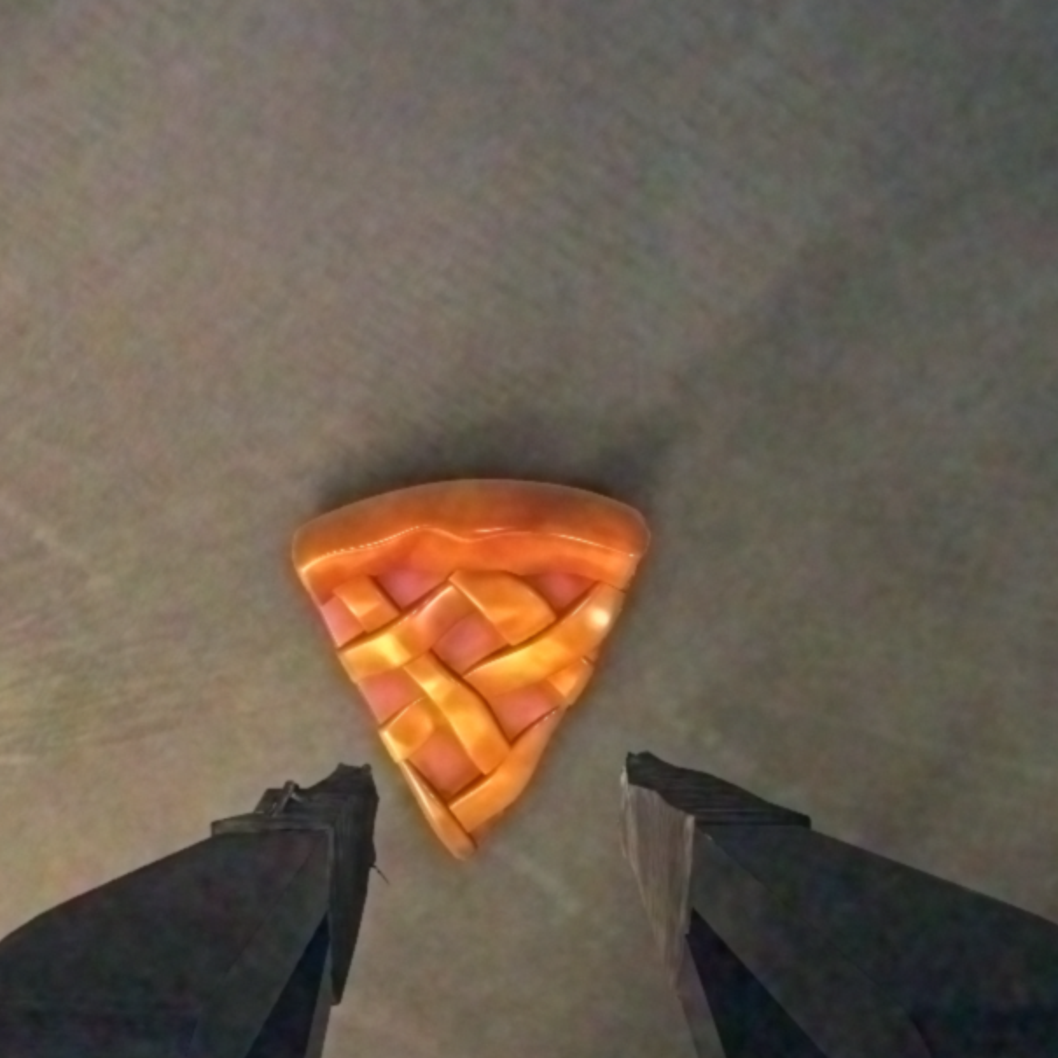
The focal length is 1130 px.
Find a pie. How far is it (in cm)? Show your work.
Position in the image: (455, 569)
Endpoints: (365, 702), (643, 555)
Apparent span = √((643 - 365)² + (702 - 555)²) = 314 px
Actual span ≈ 5.3 cm
Distance = focal length · actual span / apparent span = 1130 · 5.3 / 314 = 19.1 cm
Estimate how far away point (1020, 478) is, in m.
0.186
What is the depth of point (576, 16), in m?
0.159
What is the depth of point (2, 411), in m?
0.188
